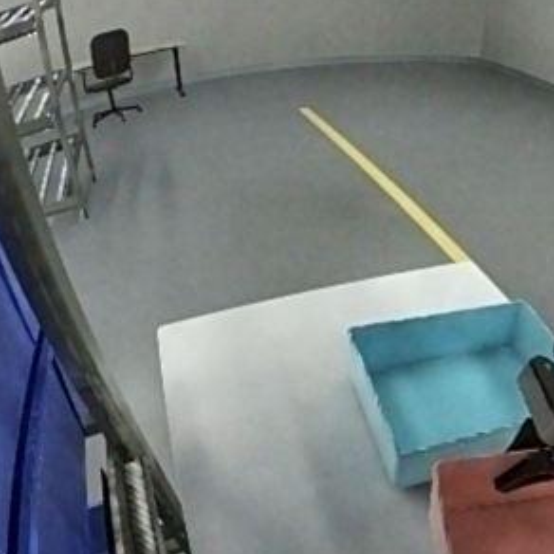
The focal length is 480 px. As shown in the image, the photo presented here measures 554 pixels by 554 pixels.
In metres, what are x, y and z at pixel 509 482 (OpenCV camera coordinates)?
(0.229, 0.198, 0.398)

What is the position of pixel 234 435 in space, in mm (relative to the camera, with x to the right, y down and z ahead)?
(-67, 233, 683)

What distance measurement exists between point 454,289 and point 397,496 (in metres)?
0.49

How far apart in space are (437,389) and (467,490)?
0.29 meters

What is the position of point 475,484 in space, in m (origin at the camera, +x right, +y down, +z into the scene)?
(0.204, 0.210, 0.428)

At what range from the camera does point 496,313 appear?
73.7cm

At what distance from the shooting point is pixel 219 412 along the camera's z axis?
2.371 ft

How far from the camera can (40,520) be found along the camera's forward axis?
0.37m

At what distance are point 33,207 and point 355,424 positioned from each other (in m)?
0.52

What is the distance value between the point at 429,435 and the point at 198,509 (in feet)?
1.15

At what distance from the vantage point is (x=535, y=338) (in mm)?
700

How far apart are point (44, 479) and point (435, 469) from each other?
39.4cm

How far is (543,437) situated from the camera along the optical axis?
0.32m

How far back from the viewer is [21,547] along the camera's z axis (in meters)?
0.30

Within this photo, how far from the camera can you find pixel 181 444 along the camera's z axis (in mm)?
678

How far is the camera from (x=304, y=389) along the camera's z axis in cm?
74.5

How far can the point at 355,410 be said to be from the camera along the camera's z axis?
70.0cm
